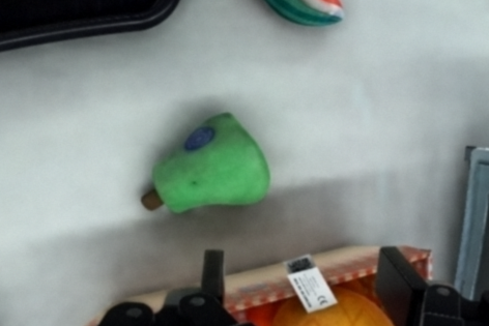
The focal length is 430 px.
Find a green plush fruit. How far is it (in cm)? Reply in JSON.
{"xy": [207, 158], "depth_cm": 28.4}
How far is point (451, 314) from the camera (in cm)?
11.4
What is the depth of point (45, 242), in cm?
32.0
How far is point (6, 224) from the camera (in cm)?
30.9
